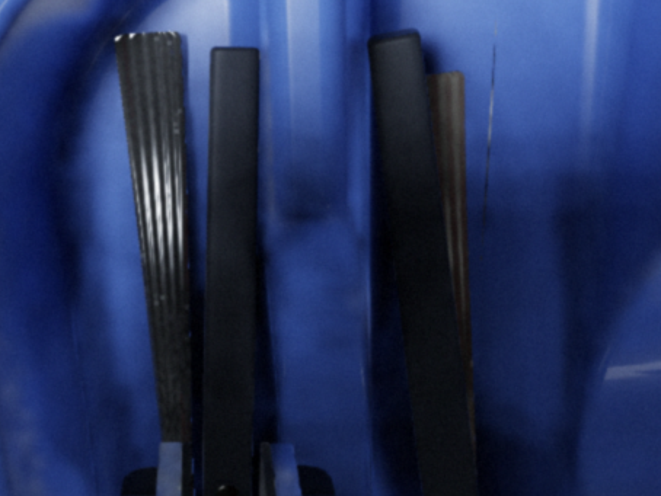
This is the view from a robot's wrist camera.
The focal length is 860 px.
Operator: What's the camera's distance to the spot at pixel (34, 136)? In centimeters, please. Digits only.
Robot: 16.9
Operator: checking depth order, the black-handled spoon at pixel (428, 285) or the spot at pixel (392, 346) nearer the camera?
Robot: black-handled spoon at pixel (428, 285)
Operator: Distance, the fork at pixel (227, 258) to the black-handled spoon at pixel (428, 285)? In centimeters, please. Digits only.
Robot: 4.2
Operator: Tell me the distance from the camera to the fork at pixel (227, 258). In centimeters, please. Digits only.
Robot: 18.1
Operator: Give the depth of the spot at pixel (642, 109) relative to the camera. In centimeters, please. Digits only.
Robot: 16.6
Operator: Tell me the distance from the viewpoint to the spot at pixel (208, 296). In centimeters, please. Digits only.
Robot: 18.3
